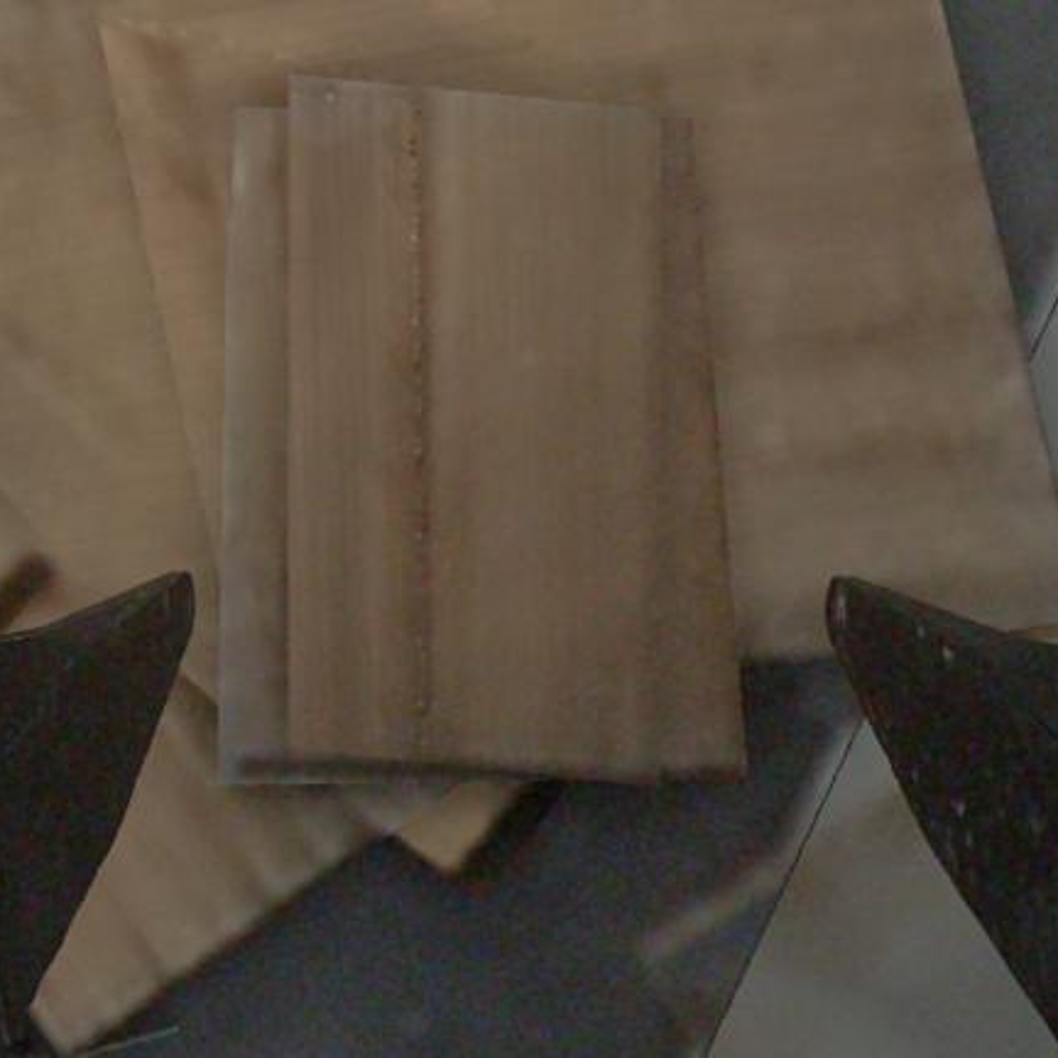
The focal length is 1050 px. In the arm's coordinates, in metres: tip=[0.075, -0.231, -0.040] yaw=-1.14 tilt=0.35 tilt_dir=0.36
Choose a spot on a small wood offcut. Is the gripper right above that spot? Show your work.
Small wood offcut: at (517, 224)
Spot straight below the gripper: (488, 566)
Offset right in the picture ~ 0.005 m
Offset up in the picture ~ 0.058 m
Picture right, in the arm's axes = (cos(yaw), sin(yaw)) = (cos(-1.14), sin(-1.14)) = (0.418, -0.909)
Picture up, in the arm's axes = (-sin(yaw), cos(yaw)) = (0.909, 0.418)
Move = offset right * picture right + offset up * picture up = 0.005 * (0.418, -0.909) + 0.058 * (0.909, 0.418) = (0.055, 0.020) m
Target = tip + move = (0.075, -0.231) + (0.055, 0.020) = (0.130, -0.211) m
Length of the move = sqrt(0.055**2 + 0.020**2) = 0.059 m
Lined up (within 0.02 m)? 0.059 >= 0.02, so no
